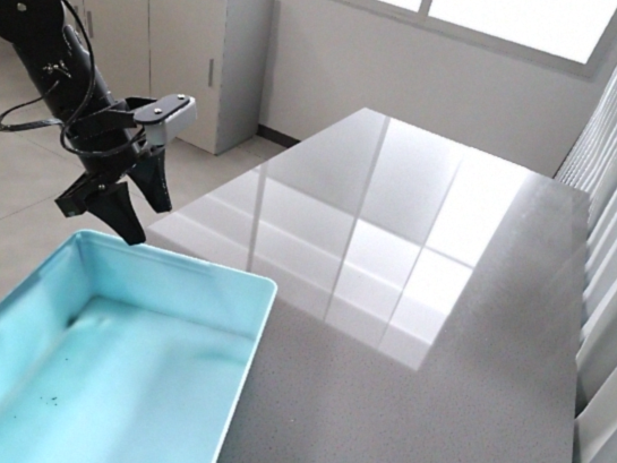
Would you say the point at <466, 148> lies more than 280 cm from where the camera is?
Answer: no
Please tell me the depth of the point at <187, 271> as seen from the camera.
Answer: approx. 51.9 cm
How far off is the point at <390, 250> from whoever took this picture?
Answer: approx. 77.2 cm
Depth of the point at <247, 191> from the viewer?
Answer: approx. 83.2 cm
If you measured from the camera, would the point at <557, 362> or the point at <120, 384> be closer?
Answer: the point at <120, 384>
